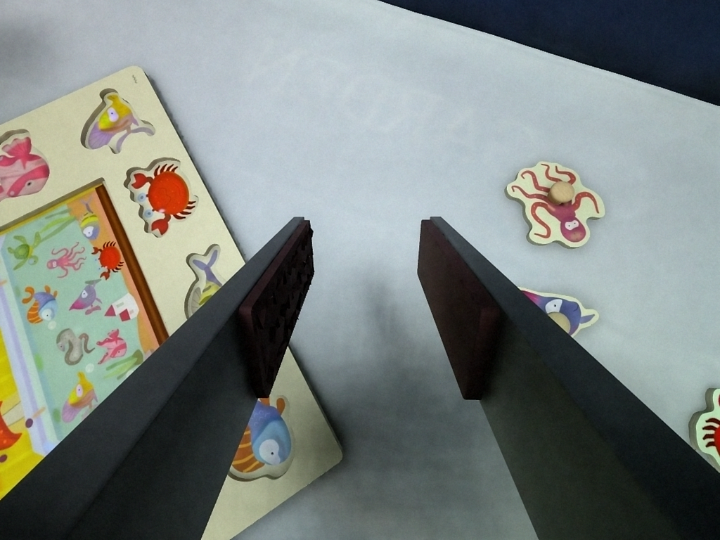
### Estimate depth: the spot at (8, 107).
about 21.8 centimetres

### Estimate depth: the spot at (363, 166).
about 19.8 centimetres

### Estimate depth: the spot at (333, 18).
about 23.4 centimetres

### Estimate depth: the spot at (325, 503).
about 14.9 centimetres

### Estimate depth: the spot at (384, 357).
about 16.6 centimetres

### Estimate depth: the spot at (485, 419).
about 15.7 centimetres

